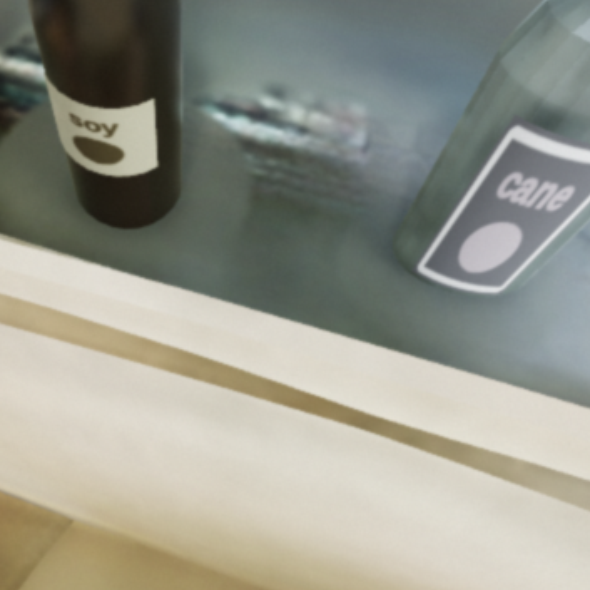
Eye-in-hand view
Estimate how far from the lens the clear bottle seen at [540, 106] is.
A: 24.2 cm B: 52.1 cm
Answer:
A
Can you tell how far the surface at [331, 530] is from the camera?
A: 39.8 cm B: 24.9 cm C: 9.8 cm D: 15.6 cm
Answer:
C
Say the depth of the surface at [169, 35].
A: 50.9 cm B: 24.6 cm C: 216.9 cm D: 105.1 cm
Answer:
B
The surface at [37, 515] and the surface at [147, 457]: which is further from the camera?
A: the surface at [37, 515] B: the surface at [147, 457]
Answer:
A
How far does the camera sit from the surface at [176, 81]?
A: 51.0 cm B: 96.3 cm C: 27.0 cm
Answer:
C
